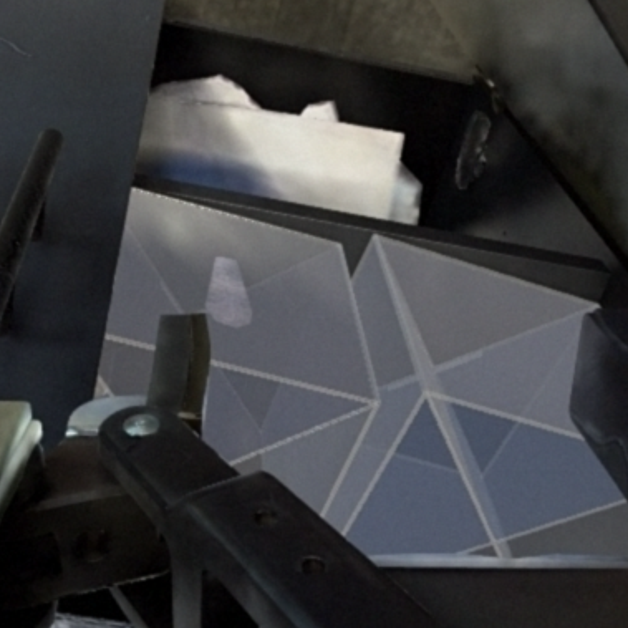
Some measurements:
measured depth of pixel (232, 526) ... 93 mm.
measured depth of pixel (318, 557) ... 89 mm.
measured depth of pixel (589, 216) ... 637 mm.
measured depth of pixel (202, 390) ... 134 mm.
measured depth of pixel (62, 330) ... 331 mm.
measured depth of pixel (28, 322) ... 330 mm.
